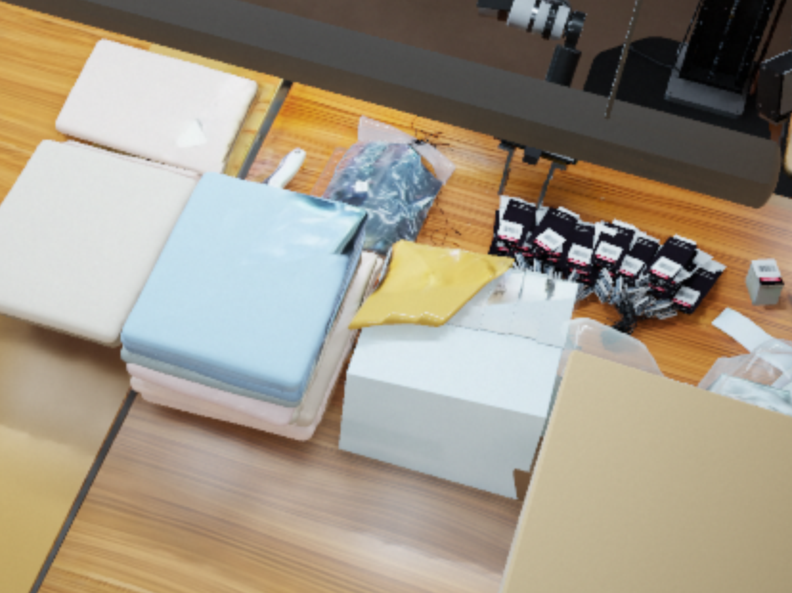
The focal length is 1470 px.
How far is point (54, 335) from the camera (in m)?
2.304
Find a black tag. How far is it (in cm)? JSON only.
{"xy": [511, 211], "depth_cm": 246.5}
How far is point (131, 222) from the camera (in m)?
2.243
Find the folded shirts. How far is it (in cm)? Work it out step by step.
Position in the image: (205, 326)
Edge pixels: (159, 259), (336, 313)
Size in the image = sqrt((336 - 159)^2 + (313 - 259)^2) = 185 px
True size ≈ 26.6 cm
Depth = focal length * true size / size in the image = 1470 * 26.6 / 185 = 211.4 cm
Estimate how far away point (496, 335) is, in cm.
207.3
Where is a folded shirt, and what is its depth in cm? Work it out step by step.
Position in the image: (144, 109)
Edge pixels: (76, 83), (240, 131)
Size in the image = sqrt((240 - 76)^2 + (131 - 83)^2) = 171 px
True size ≈ 31.6 cm
Depth = focal length * true size / size in the image = 1470 * 31.6 / 171 = 271.6 cm
